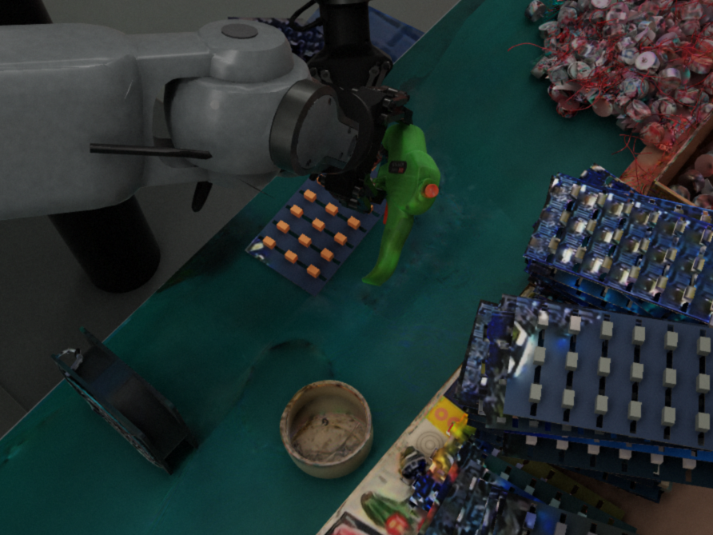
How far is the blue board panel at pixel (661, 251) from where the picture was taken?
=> Somewhere near 781 mm.
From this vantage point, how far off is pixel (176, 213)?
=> Looks like 1560 mm.
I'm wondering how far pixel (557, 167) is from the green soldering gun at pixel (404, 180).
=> Estimated: 279 mm.
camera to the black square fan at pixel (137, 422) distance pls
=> 763 mm or so.
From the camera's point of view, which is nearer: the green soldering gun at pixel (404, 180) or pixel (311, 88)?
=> That's pixel (311, 88).
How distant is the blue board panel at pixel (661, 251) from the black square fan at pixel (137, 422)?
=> Estimated: 481 mm.
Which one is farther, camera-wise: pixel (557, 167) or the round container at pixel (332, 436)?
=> I'd go with pixel (557, 167).
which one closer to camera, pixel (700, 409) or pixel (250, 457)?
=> Pixel (700, 409) is nearer.
